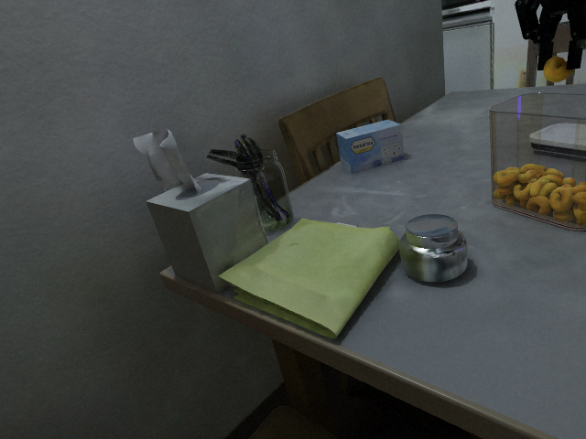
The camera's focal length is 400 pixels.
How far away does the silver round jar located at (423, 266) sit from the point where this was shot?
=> 47.5 cm from the camera.
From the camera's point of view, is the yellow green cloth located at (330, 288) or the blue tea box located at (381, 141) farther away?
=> My answer is the blue tea box.
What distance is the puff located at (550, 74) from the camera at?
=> Approximately 56.2 cm.
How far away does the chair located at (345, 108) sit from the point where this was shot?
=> Roughly 107.0 cm.
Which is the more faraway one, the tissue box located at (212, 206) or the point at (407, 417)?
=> The point at (407, 417).
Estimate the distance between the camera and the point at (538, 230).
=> Depth: 53.7 cm.
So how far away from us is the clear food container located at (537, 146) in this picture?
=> The clear food container located at (537, 146) sits about 51.3 cm away.
